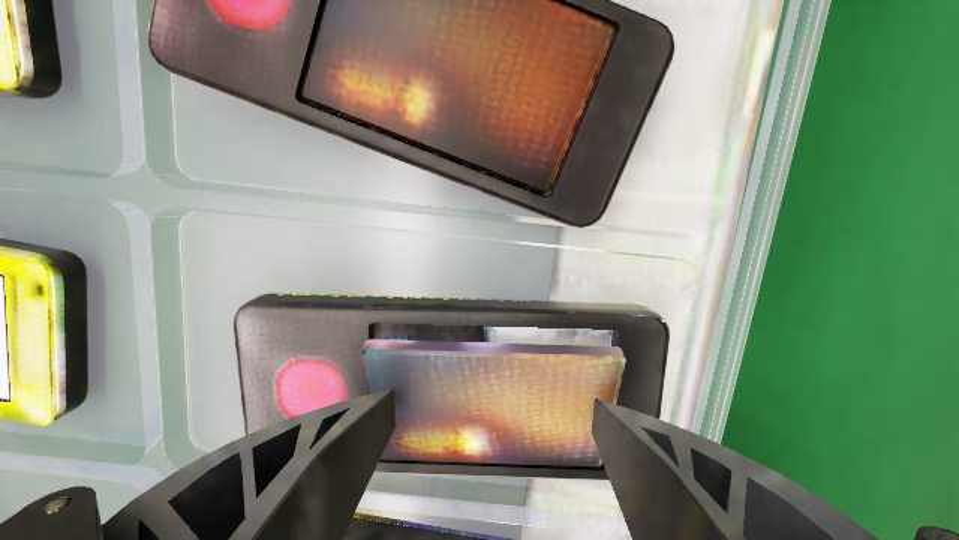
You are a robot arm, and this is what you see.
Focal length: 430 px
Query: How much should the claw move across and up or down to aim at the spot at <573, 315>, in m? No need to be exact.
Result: right 0.02 metres; up 0.03 metres
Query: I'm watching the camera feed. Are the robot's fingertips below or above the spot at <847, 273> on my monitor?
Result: below
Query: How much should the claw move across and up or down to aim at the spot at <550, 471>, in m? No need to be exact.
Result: right 0.02 metres; down 0.02 metres
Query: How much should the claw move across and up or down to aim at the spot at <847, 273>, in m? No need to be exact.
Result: right 0.12 metres; up 0.04 metres
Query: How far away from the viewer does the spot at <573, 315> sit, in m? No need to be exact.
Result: approx. 0.12 metres
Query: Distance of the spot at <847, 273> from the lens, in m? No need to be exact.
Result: approx. 0.14 metres
